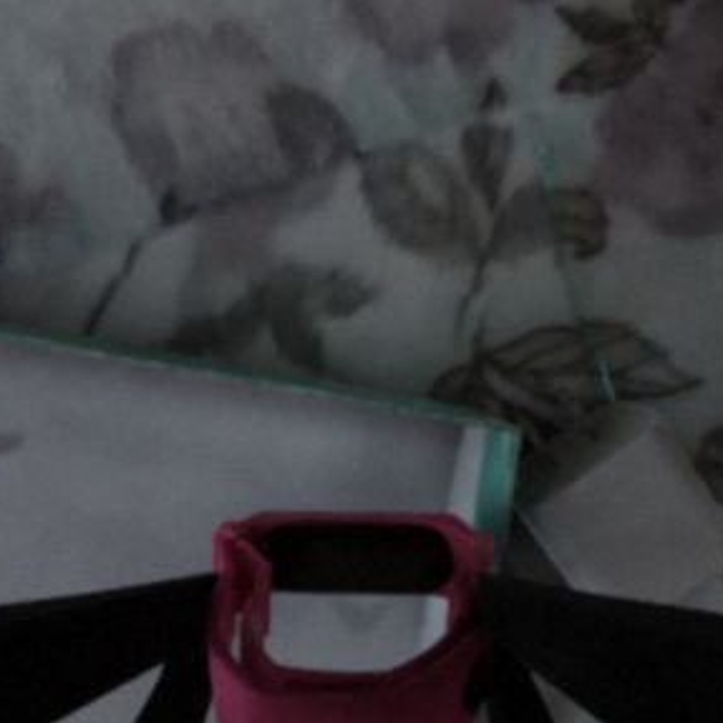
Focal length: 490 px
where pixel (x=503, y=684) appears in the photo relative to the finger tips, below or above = below
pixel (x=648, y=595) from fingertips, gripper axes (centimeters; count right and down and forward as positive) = 7.4, 1.4, 2.9
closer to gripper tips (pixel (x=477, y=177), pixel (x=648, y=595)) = pixel (x=648, y=595)
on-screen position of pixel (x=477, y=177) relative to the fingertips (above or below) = above
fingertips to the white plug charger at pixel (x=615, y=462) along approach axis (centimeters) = 2.7
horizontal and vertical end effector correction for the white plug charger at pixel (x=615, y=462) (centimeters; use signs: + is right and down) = 6.2, -2.1
